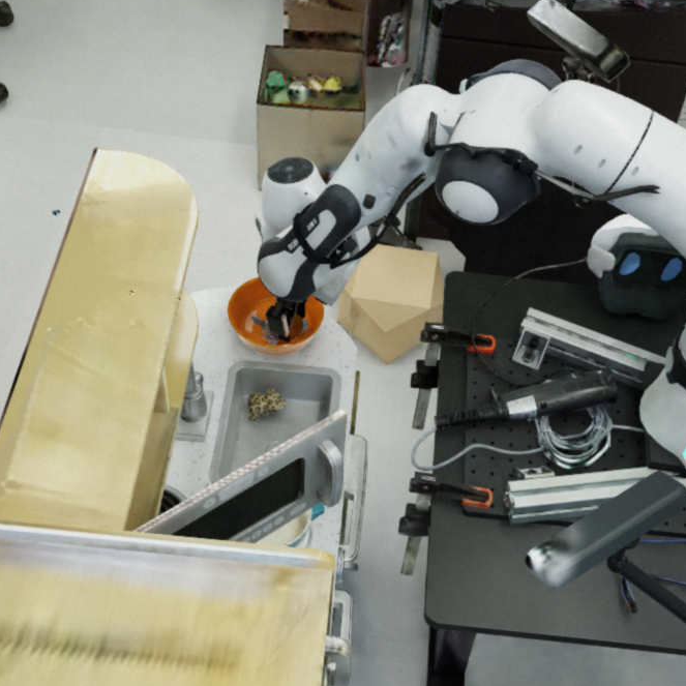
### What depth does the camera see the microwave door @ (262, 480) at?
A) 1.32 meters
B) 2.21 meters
A

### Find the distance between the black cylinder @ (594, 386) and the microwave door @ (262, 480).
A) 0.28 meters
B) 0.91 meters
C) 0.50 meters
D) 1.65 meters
C

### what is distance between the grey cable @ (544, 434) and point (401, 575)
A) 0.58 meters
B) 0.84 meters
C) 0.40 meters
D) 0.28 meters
B

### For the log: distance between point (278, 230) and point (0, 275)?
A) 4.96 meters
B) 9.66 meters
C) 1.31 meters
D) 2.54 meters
C

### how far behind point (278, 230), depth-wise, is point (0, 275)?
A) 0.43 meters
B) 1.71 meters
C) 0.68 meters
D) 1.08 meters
D

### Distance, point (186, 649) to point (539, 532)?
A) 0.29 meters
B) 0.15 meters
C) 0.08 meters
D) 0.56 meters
D

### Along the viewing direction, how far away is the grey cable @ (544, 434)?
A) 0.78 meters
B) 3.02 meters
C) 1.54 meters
C

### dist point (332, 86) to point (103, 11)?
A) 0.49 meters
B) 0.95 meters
B

